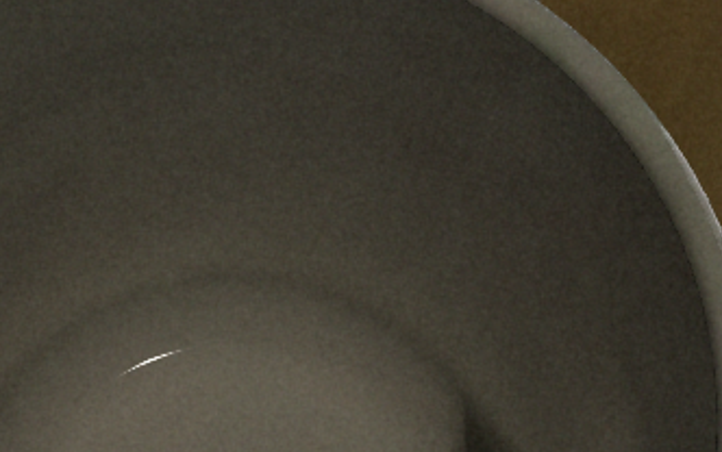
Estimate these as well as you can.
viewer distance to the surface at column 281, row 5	128 millimetres
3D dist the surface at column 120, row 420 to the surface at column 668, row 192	100 millimetres
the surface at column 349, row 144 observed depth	149 millimetres
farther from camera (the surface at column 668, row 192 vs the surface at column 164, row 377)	the surface at column 164, row 377
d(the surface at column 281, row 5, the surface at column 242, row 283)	70 millimetres
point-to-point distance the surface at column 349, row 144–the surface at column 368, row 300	41 millimetres
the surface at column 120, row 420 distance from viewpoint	191 millimetres
